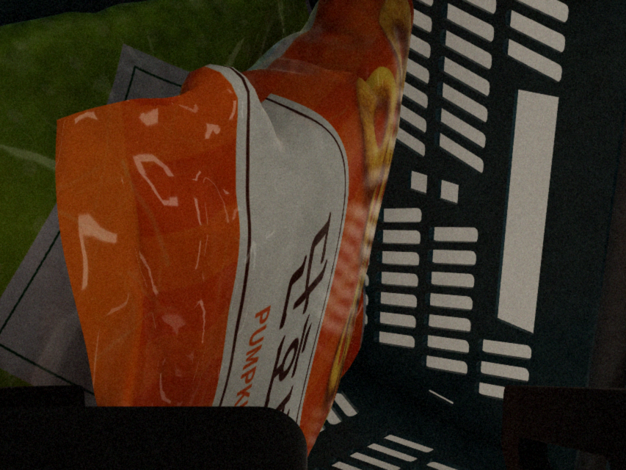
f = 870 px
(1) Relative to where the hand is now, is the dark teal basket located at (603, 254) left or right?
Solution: right
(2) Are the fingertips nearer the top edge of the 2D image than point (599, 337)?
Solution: no
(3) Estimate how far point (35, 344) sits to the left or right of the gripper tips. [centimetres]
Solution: left by 7.1 cm
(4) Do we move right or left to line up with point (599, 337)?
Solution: right
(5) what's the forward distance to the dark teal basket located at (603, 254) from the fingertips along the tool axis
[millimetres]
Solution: 88 mm
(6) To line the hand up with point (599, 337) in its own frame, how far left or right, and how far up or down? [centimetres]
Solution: right by 9.7 cm and down by 1.4 cm
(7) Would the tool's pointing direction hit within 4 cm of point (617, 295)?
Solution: no
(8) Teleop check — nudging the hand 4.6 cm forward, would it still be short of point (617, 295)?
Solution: yes
